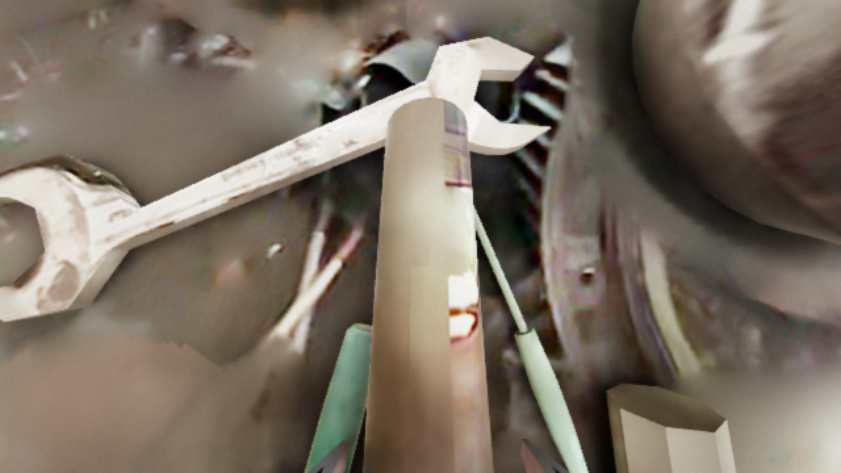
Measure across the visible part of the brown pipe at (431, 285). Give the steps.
Real size ≈ 3.1 cm
Edges: (375, 285), (479, 285)
Apparent size = 479 - 375 = 104 px
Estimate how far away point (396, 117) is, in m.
0.096
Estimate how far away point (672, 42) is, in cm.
9.9
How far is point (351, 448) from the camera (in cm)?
9.5
